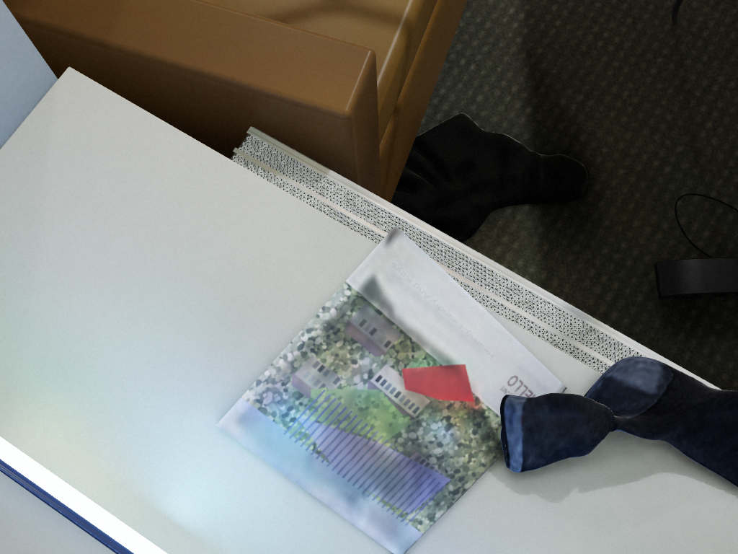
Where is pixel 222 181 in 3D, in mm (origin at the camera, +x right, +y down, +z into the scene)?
(-155, -101, 921)

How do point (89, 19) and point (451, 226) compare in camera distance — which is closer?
point (89, 19)

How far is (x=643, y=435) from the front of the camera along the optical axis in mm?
775

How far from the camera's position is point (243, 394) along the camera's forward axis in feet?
2.78

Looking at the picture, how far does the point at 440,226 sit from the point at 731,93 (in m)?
0.68

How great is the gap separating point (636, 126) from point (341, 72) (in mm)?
939

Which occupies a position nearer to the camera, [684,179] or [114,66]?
[114,66]

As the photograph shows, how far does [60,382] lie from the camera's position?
2.815 ft

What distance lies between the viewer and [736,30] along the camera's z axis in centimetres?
184.8

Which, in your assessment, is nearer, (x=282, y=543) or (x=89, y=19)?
(x=282, y=543)

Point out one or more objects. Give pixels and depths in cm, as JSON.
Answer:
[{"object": "dark blue cloth", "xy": [553, 418], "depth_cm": 78.0}, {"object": "printed paper", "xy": [408, 409], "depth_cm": 83.4}]

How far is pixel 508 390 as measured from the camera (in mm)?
836

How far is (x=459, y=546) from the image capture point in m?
0.80

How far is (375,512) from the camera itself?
2.644 feet

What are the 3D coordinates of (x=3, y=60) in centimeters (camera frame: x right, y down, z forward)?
(-37.0, -21.9, 88.0)

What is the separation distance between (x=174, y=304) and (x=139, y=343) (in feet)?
0.17

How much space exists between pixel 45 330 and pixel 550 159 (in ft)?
3.75

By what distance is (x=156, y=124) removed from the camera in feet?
3.10
